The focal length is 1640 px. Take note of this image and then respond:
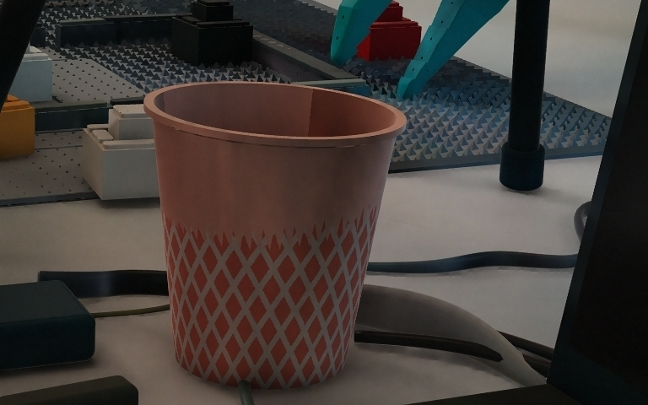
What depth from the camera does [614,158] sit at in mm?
429

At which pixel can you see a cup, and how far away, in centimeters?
(228, 160), 43.5 centimeters

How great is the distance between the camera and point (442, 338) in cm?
49.3

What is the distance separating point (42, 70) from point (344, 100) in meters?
0.294

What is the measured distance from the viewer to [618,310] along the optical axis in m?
0.422

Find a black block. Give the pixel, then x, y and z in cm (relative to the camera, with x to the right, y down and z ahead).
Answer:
(203, 32), at (-6.2, -8.8, 84.4)

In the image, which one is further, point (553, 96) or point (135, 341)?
point (553, 96)

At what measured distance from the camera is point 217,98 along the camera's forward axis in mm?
491

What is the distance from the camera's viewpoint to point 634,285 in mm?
417

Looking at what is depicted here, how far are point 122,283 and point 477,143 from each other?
25.3cm

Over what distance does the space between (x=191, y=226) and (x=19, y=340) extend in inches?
2.35

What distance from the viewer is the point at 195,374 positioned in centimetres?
46.8

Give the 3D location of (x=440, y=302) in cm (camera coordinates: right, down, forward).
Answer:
(3.5, 3.0, 49.8)

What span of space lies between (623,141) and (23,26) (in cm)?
21.0

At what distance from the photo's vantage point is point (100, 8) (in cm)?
98.4

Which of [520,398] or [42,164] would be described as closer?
[520,398]

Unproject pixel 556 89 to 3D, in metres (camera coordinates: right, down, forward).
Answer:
(0.122, -0.059, 0.862)

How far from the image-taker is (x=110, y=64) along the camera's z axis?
2.784 feet
